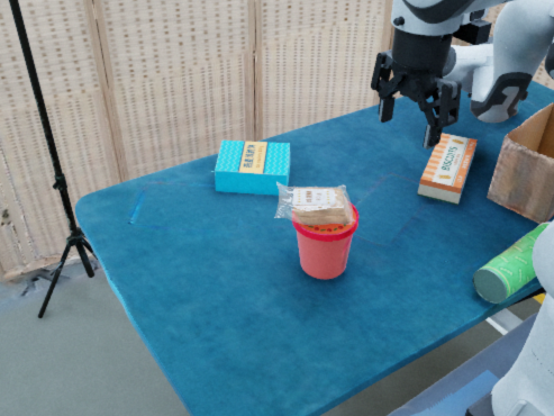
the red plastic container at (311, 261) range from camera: 987 mm
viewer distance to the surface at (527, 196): 1143 mm
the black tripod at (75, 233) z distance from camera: 1775 mm
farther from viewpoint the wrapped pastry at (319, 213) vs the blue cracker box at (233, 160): The blue cracker box
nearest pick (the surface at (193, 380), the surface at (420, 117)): The surface at (193, 380)
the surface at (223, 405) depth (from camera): 810 mm
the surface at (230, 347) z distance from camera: 892 mm
